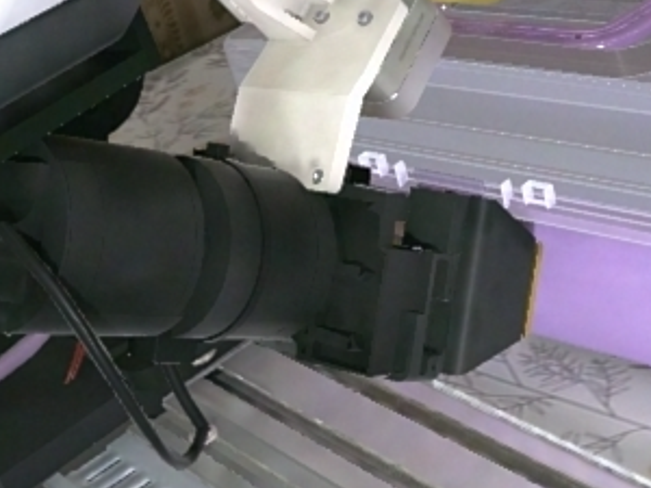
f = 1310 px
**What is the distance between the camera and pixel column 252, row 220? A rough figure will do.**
I'd say 40 cm.

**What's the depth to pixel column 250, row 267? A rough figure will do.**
It's about 40 cm away.

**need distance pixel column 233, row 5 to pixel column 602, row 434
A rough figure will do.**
Just about 20 cm.

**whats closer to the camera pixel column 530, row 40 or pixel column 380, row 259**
That's pixel column 380, row 259.

